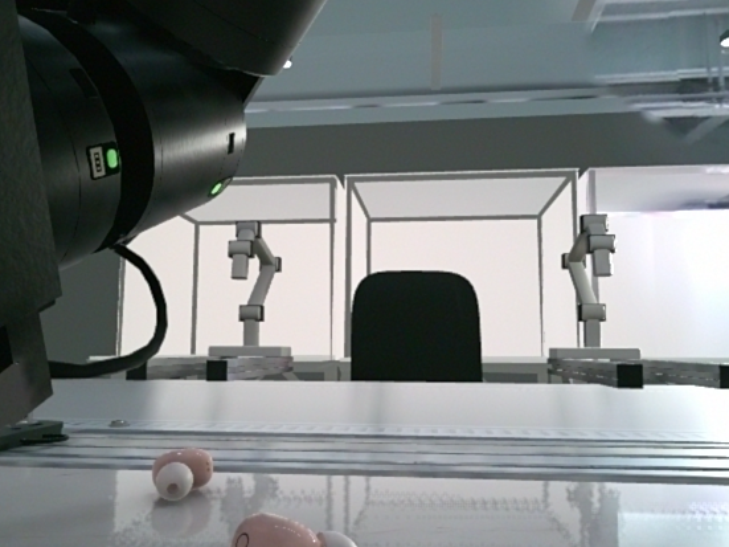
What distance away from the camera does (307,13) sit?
0.462 feet

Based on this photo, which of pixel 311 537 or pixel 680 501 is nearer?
pixel 311 537

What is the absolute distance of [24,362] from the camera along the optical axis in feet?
0.283

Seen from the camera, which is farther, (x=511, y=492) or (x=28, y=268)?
(x=511, y=492)

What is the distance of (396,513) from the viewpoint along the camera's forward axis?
0.613ft

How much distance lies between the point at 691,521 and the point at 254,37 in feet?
0.602

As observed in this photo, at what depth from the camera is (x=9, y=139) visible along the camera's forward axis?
0.240 feet

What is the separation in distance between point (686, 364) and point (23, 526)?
81.3cm

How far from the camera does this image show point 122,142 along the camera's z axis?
140mm

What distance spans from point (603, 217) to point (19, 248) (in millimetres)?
1108

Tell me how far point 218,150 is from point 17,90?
95 mm

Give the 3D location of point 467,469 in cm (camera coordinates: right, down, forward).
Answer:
(4.5, 8.5, 25.6)

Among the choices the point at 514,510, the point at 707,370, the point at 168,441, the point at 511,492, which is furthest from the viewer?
the point at 707,370

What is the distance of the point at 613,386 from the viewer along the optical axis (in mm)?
723

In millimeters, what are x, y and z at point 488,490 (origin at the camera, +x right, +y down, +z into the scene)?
(46, 80, 218)

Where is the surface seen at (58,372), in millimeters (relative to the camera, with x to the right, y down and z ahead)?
(-72, 23, 140)

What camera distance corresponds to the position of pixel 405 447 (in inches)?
12.40

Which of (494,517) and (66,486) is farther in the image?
(66,486)

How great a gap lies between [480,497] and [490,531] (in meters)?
0.040

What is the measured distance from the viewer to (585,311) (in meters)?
1.084

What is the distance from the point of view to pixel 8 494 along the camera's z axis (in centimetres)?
20.9

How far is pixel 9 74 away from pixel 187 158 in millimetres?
81

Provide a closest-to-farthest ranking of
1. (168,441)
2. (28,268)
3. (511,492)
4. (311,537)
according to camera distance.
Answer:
(28,268) → (311,537) → (511,492) → (168,441)
